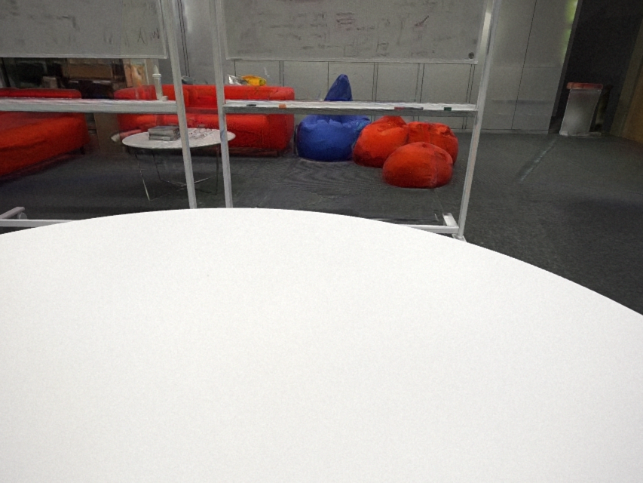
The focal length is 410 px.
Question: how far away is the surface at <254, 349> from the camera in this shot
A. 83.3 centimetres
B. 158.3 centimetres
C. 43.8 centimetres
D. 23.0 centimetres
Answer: C. 43.8 centimetres

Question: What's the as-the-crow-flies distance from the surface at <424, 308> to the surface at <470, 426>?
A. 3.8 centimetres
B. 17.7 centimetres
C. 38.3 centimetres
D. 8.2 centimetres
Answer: B. 17.7 centimetres

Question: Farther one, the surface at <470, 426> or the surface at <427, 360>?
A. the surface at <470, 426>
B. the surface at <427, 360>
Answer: B. the surface at <427, 360>

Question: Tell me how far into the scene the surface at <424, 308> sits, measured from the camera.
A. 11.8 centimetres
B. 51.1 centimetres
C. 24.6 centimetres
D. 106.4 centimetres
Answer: B. 51.1 centimetres

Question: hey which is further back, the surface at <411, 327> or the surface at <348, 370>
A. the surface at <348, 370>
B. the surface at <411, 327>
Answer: B. the surface at <411, 327>

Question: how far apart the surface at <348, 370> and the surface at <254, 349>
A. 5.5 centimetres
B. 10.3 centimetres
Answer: B. 10.3 centimetres

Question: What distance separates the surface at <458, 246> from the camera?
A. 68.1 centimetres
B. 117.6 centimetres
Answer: A. 68.1 centimetres

